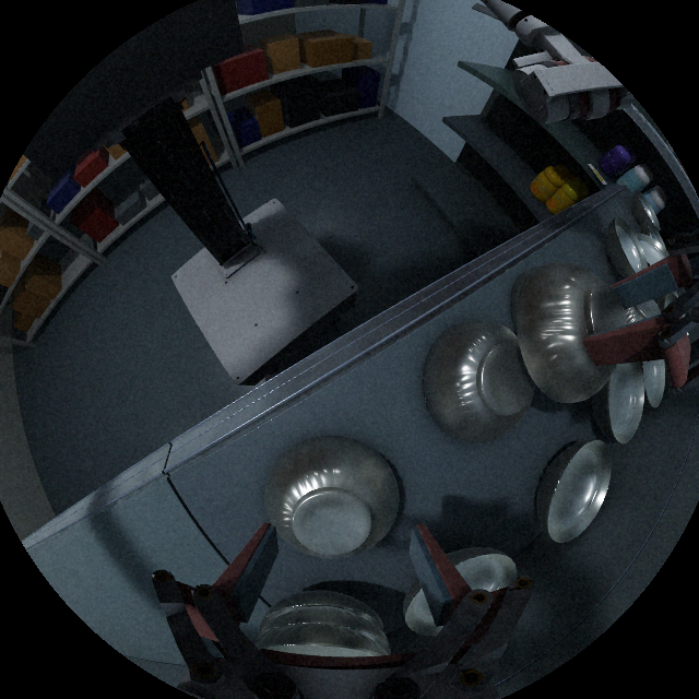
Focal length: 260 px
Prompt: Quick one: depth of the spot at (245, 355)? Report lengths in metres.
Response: It's roughly 0.865m from the lens.

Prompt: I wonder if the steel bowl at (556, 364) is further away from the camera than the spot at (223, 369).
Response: No.

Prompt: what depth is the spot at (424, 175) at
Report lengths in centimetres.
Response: That's 137.2cm.

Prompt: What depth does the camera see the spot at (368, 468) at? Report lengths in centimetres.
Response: It's roughly 18.3cm from the lens.

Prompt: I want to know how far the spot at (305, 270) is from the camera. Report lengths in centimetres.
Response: Around 92.1cm.

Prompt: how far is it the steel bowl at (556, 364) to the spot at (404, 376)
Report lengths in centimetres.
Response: Around 12.6cm.

